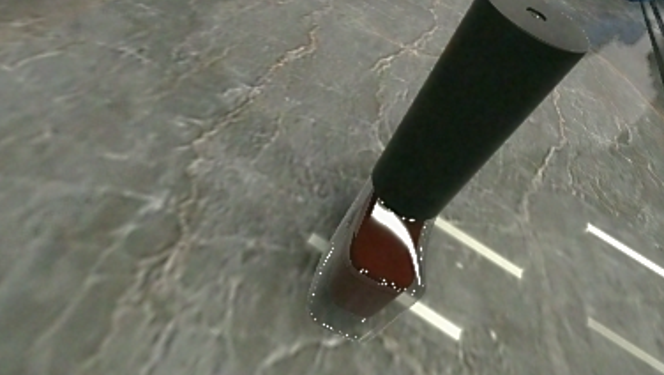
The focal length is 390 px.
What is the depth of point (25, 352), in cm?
6.0
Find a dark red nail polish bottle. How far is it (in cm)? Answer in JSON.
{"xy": [394, 255], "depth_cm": 6.4}
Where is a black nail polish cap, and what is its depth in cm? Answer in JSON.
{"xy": [477, 91], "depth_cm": 4.9}
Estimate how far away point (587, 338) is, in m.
0.10
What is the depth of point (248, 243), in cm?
8.4
